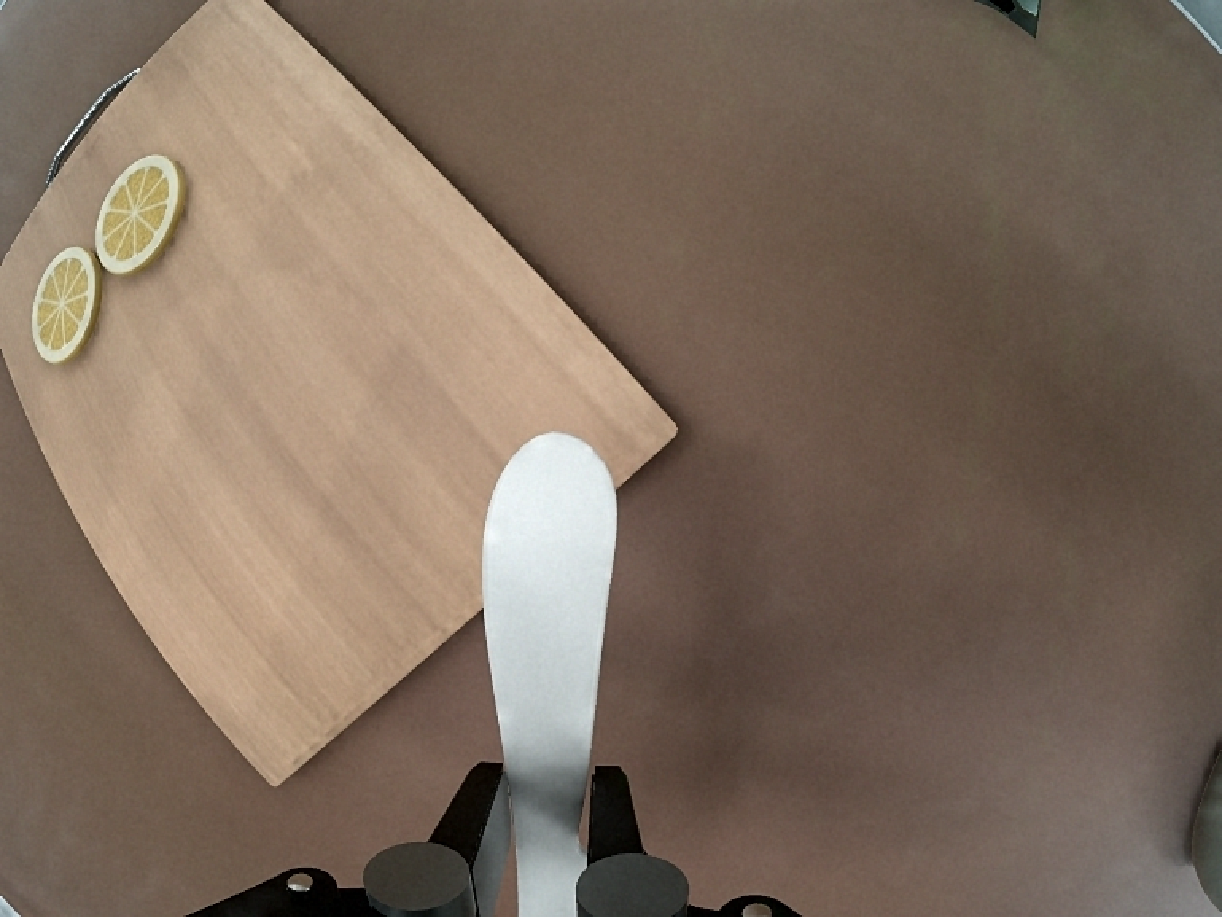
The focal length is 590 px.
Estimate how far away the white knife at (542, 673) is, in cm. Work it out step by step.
Physical size ~ 2.2 cm
Edge pixels: (490, 669), (598, 679)
Size in the image = sqrt((598 - 490)**2 + (679 - 669)**2) = 108 px
Distance = focal length * physical size / size in the image = 590 * 2.2 / 108 = 12.0 cm
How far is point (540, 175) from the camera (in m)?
0.21
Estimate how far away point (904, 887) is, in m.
0.22
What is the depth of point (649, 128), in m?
0.21
